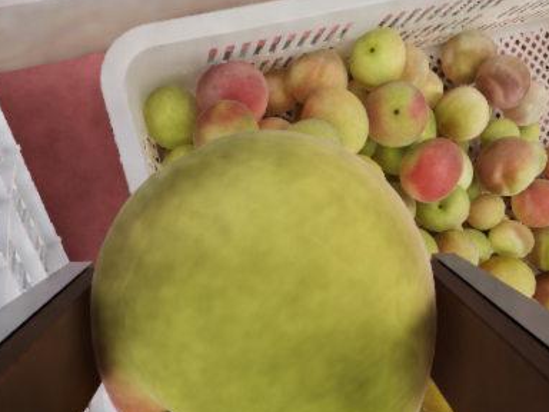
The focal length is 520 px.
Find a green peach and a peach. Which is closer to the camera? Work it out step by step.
Green peach: pixel (305, 296), depth ≈ 5.6 cm
Peach: pixel (465, 47), depth ≈ 55.9 cm
Depths: 5.6 < 55.9
Answer: green peach
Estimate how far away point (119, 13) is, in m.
0.432
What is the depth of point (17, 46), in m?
0.446
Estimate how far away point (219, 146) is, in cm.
6.6
